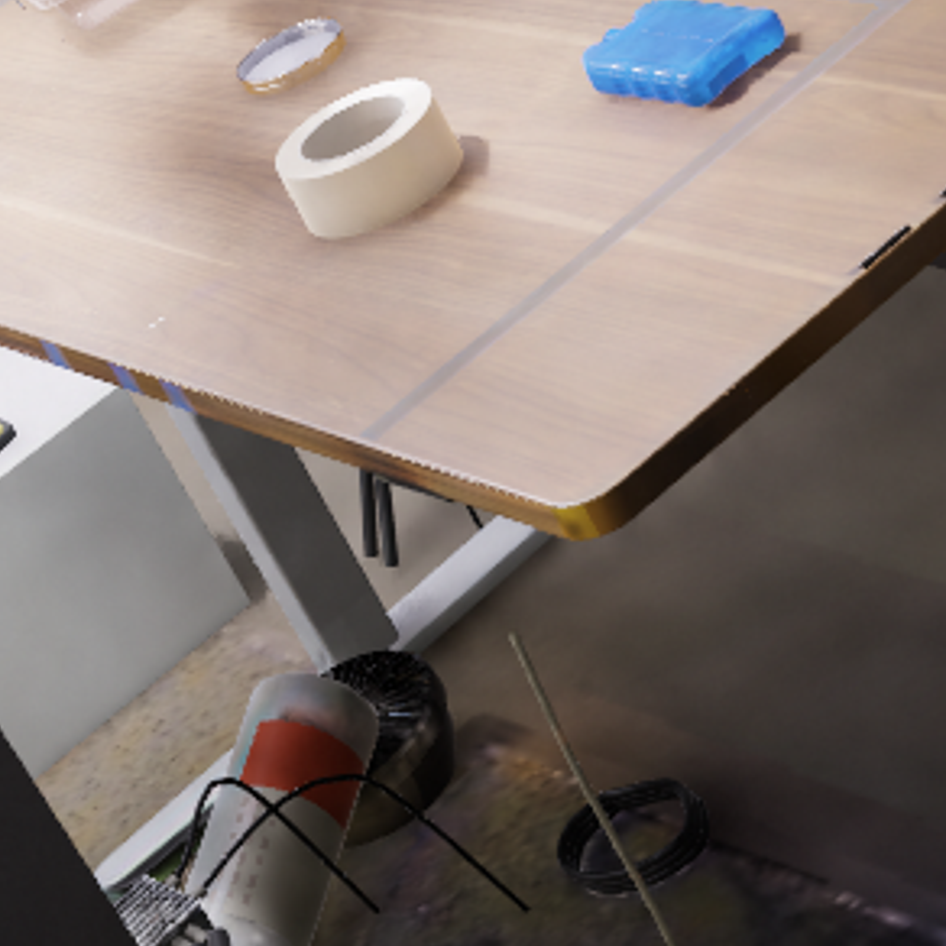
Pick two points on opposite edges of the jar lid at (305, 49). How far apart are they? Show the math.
Real size ≈ 8.2 cm
Edge pixels: (243, 81), (341, 32)
Size in the image = sqrt((341 - 243)^2 + (81 - 32)^2) = 110 px
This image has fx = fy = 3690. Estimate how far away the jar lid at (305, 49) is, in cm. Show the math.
Distance from the camera = focal length * real size / size in the image = 3690 * 8.2 / 110 = 275.1 cm
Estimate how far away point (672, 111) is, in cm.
238.8
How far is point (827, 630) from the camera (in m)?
3.451
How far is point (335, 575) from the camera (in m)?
3.655
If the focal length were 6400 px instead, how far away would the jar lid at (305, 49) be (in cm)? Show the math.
Distance from the camera = focal length * real size / size in the image = 6400 * 8.2 / 110 = 477.1 cm
